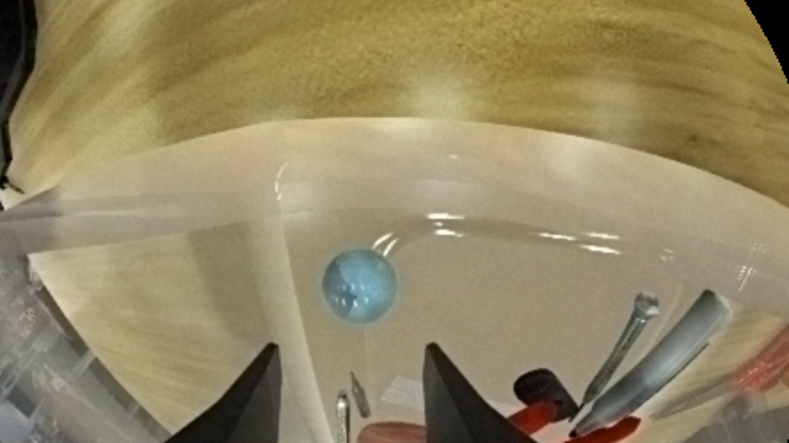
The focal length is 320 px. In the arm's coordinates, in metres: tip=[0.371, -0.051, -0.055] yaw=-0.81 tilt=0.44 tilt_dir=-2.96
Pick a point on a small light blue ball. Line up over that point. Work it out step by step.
Small light blue ball: at (361, 301)
Spot straight below the gripper: (364, 324)
Error right in the image ≈ -0.001 m
Error up in the image ≈ 0.012 m
Image right, in the arm's axes = (cos(yaw), sin(yaw)) = (cos(-0.81), sin(-0.81)) = (0.689, -0.724)
Image up, in the arm's axes = (-sin(yaw), cos(yaw)) = (0.724, 0.689)
Move = error right × image right + error up × image up = -0.001 × (0.689, -0.724) + 0.012 × (0.724, 0.689) = (0.008, 0.009) m
New position = tip + move = (0.371, -0.051) + (0.008, 0.009) = (0.379, -0.042) m
Distance to move = √(0.008² + 0.009²) = 0.012 m
Already lined up (within 0.02 m)? 0.012 < 0.02, so yes
